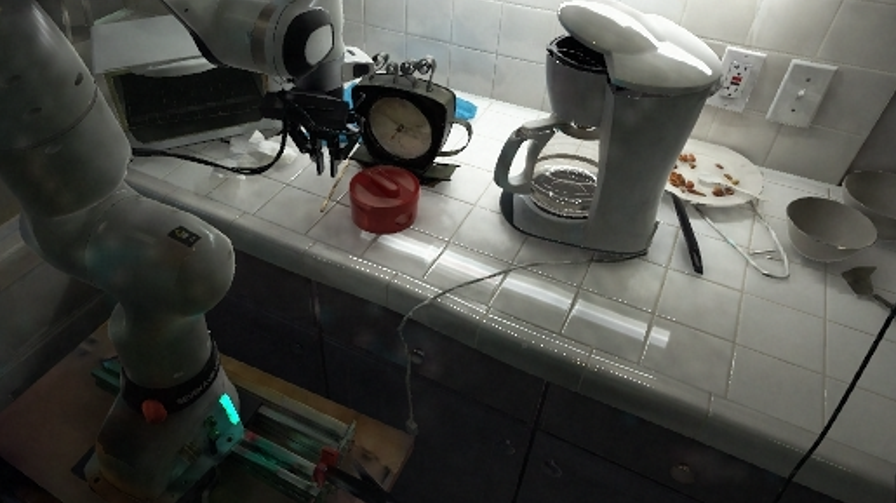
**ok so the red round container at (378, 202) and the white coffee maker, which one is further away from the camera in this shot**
The red round container

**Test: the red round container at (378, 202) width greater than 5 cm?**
Yes

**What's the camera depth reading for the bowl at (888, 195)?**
106.1 cm

